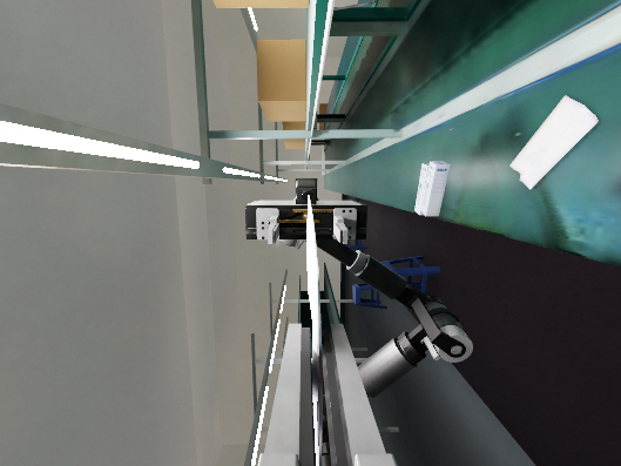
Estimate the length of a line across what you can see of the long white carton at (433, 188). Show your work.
True span ~ 18.1 cm
Edge pixels: (428, 215), (440, 161)
Span in the image = sqrt((440 - 428)**2 + (215 - 161)**2) = 55 px
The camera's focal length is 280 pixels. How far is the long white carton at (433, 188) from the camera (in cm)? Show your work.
Distance from the camera = focal length * true span / span in the image = 280 * 18.1 / 55 = 92.1 cm
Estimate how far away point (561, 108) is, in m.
0.497
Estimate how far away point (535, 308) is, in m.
1.461
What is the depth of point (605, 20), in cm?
42.9
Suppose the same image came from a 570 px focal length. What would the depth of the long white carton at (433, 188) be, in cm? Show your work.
Distance from the camera = focal length * true span / span in the image = 570 * 18.1 / 55 = 187.6 cm
